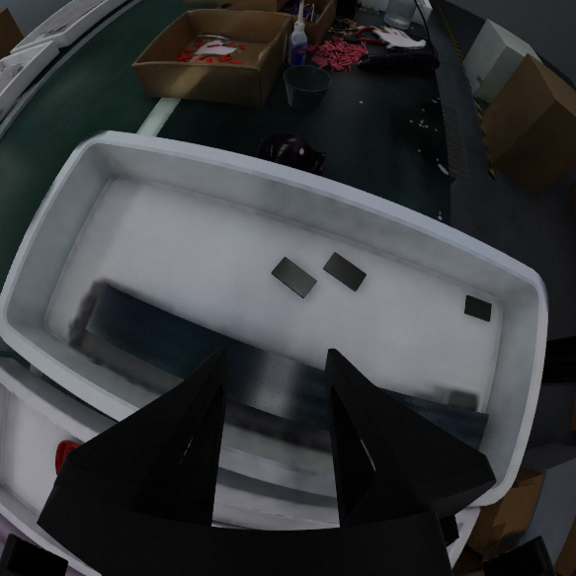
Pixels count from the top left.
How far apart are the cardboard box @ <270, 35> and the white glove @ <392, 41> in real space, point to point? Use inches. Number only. 10.3
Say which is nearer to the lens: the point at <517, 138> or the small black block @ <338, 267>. small black block @ <338, 267>
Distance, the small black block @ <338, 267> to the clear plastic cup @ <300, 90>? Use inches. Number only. 10.1
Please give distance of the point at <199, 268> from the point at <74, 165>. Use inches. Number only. 5.0
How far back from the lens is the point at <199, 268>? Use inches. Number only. 7.6
